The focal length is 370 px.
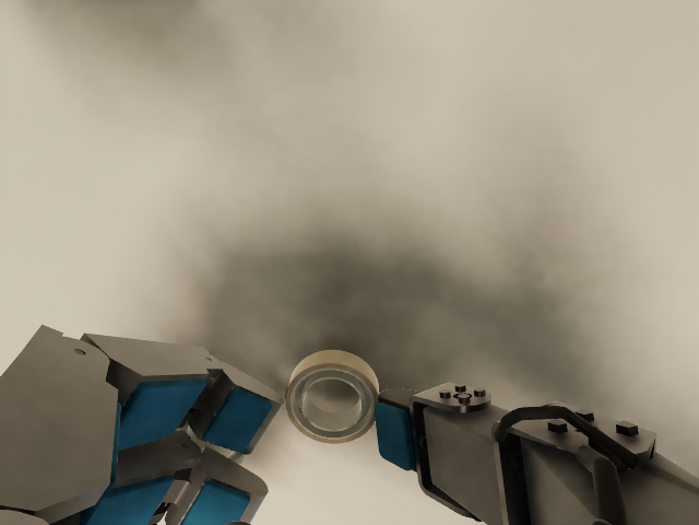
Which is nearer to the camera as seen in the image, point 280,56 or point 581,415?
point 581,415

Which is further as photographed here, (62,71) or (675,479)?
(62,71)

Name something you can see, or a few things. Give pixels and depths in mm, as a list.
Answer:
- tape roll (318,366): 153 mm

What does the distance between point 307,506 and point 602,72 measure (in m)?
0.250

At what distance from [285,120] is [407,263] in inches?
3.13

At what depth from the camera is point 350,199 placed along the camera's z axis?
158 mm

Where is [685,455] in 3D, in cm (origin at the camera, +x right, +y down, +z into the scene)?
(16.9, 9.7, 18.5)

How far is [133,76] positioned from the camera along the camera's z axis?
14.9cm

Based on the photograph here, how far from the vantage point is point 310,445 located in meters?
0.195

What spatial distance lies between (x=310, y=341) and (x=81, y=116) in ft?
0.455

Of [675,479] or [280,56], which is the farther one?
[280,56]

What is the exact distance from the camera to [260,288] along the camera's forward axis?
0.564 feet

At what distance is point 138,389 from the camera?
0.338 feet

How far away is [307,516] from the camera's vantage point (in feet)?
0.685

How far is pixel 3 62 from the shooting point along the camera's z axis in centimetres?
15.0

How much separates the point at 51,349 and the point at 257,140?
10.2 cm

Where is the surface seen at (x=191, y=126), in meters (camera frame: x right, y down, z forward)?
(-0.066, -0.057, 0.153)

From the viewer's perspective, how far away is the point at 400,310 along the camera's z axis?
6.74 inches
